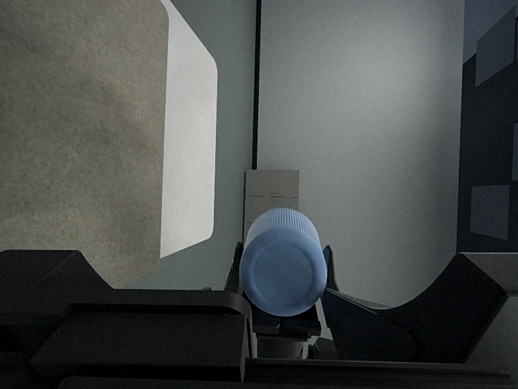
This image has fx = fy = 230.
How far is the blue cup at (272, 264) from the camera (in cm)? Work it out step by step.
Real span ≈ 5.5 cm
Opposite edges: (239, 273), (322, 252)
Apparent span = √((322 - 239)² + (273 - 252)²) = 86 px
Distance from the camera = focal length · real span / apparent span = 230 · 5.5 / 86 = 14.7 cm
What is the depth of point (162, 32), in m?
0.432
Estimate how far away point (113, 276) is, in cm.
34.3
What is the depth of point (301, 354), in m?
0.269
